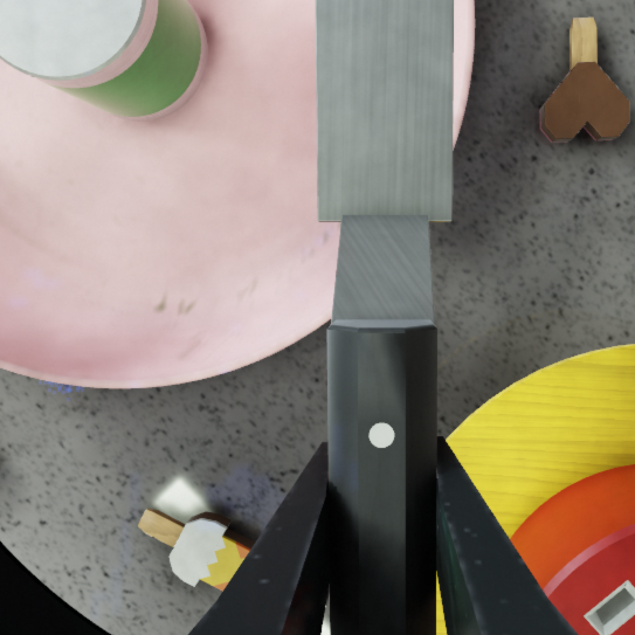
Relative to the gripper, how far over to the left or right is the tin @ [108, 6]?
7.3 centimeters to the left

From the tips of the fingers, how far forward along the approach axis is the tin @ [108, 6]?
10.4 centimeters

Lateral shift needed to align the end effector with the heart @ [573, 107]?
6.4 centimeters to the right

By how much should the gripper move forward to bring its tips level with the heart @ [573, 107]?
14.8 centimeters

